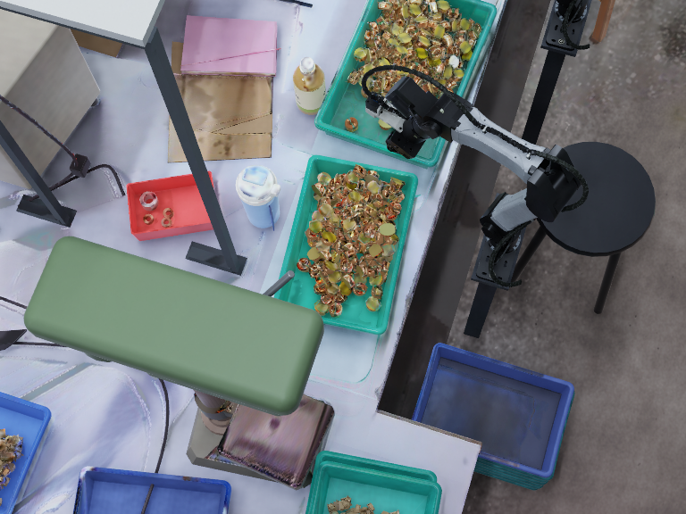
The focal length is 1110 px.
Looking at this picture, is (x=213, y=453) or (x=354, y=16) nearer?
(x=213, y=453)

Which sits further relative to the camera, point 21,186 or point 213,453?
point 21,186

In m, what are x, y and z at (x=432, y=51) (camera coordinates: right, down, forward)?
(0.203, -0.466, 2.501)

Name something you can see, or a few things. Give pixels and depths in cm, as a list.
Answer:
- green machine (145, 302): 161.9 cm
- blue tray (523, 407): 280.6 cm

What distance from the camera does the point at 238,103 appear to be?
8.377 feet

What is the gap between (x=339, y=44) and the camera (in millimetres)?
2602

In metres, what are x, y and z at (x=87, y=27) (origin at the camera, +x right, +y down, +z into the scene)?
(-0.341, -0.306, 1.474)

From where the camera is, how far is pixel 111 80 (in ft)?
8.482

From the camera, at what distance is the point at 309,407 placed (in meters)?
2.117

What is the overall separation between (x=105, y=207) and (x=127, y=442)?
532 millimetres

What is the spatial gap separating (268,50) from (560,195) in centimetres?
87.0

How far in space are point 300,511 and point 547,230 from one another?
0.957 metres

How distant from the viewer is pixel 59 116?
2416 millimetres

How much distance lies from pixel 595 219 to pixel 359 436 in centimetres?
86.6

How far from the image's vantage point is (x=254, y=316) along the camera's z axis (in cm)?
160.9

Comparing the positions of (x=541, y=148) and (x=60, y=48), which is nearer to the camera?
(x=541, y=148)

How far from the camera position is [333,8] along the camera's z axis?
8.643 feet

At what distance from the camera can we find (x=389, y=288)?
2.347 m
